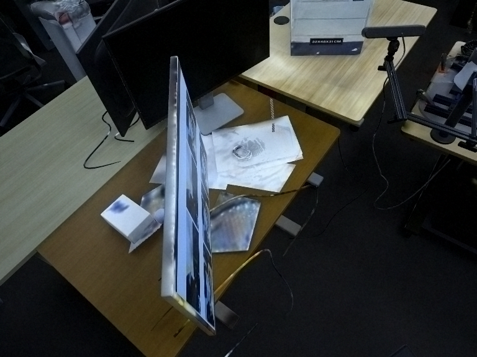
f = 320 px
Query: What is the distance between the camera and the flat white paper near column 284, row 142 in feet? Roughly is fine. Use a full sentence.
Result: The distance between the lens and the flat white paper near column 284, row 142 is 4 feet.
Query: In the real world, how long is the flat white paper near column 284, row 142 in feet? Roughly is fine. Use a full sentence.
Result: The physical length of the flat white paper near column 284, row 142 comes to roughly 1 foot.
